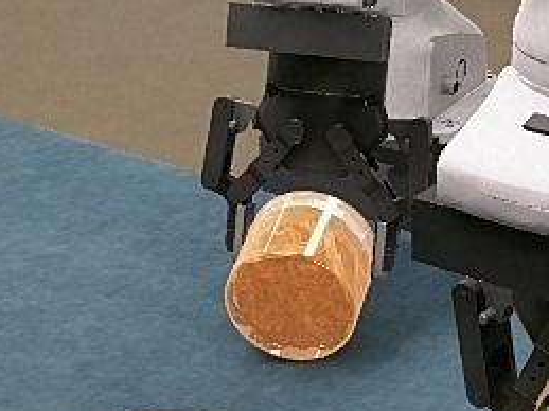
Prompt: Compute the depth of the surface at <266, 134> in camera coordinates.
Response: Depth: 86.3 cm.

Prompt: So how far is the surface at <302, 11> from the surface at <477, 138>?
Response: Approximately 32.1 cm.

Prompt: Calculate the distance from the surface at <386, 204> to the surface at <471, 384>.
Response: roughly 26.7 cm

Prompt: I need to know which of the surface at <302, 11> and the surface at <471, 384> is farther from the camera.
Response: I'd go with the surface at <302, 11>.

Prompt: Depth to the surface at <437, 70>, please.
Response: About 117.2 cm.

